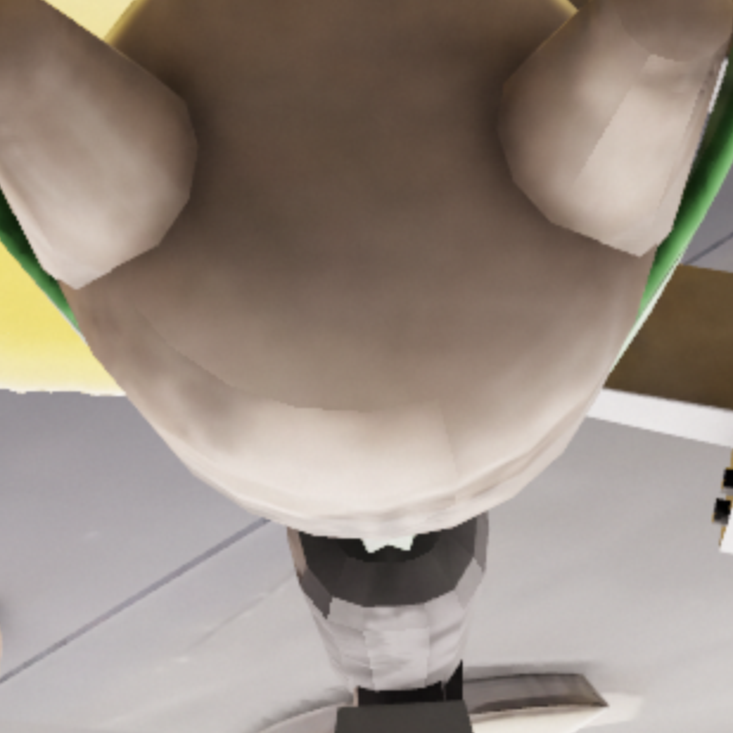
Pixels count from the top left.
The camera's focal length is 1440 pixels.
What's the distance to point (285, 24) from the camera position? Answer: 8.3 cm
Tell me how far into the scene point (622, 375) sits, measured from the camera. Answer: 19.8 cm
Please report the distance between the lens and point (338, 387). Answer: 7.9 cm
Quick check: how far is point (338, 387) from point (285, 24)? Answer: 2.1 cm
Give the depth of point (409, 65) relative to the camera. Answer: 8.2 cm
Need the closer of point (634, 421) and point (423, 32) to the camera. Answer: Point (423, 32)
